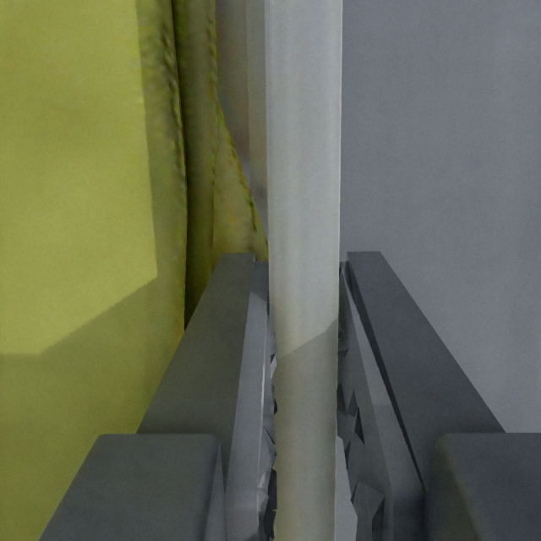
What's the depth of pixel [501, 183] in this frame (millimetres)? Leave out the unit. -> 117
From pixel [89, 305], how far is pixel [216, 160] (millimetres)? Leave out the unit. -> 34
How far does the camera sit from pixel [5, 154] (millimetres)? Leave out the unit. -> 83
Determine whether pixel [375, 84] is positioned at a distance of less than 60 mm from the camera. -> No
Where along the depth axis is pixel [72, 398], counting from the camera (millimetres)? Leave out the unit. -> 89
Estimate, in the real 3D scene, the distance from pixel [501, 183] to pixel [5, 154]. Give it in millimetres. Leave out the unit. -> 105
depth of pixel [216, 160]
Give it in millimetres. Leave out the unit. -> 87
